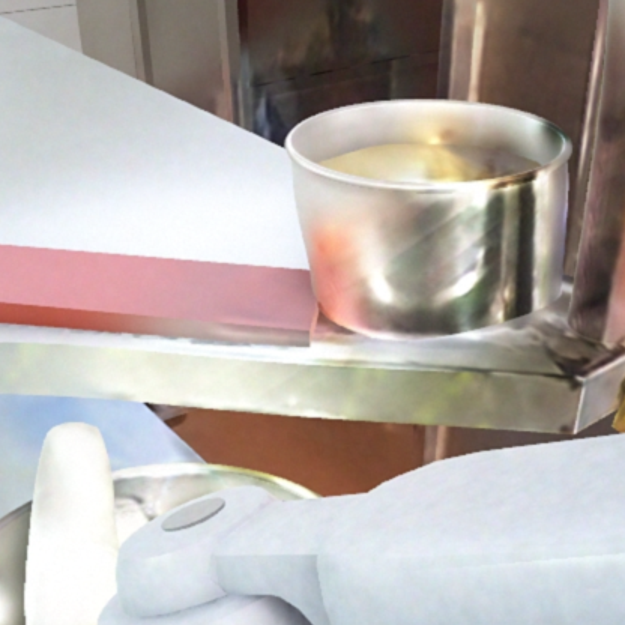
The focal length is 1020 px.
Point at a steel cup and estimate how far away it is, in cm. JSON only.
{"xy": [367, 190], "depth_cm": 43.5}
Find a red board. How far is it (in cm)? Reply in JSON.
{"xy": [212, 304], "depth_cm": 47.1}
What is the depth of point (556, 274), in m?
0.476
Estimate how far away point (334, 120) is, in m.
0.485
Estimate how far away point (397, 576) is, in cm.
24.3
